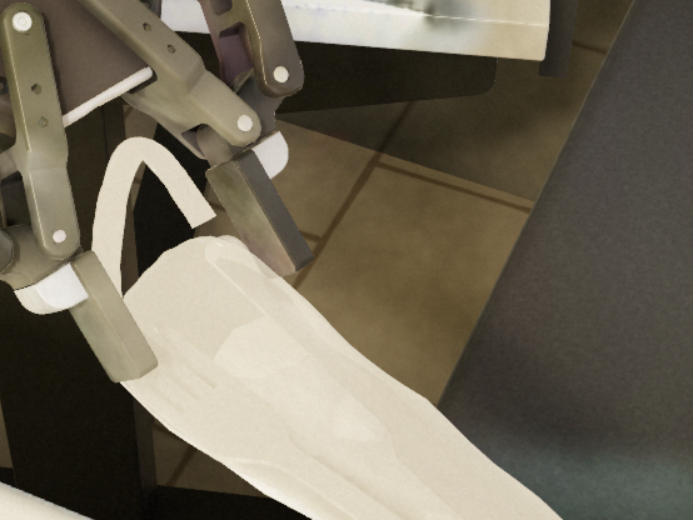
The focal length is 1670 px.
Give me the depth of the spot at pixel (x=450, y=254). Roughly 6.0 ft from the viewpoint.
Camera-to-spot at pixel (x=378, y=349) range? The depth is 5.7 ft.
From the camera's viewpoint, is the spot at pixel (x=644, y=96) closer in than the spot at pixel (x=138, y=114)? Yes.
What is the depth value of the spot at pixel (x=151, y=473)? That's 4.6 ft.
Of the spot at pixel (x=390, y=330) and the spot at pixel (x=632, y=138), which sits deeper in the scene? The spot at pixel (x=390, y=330) is deeper.
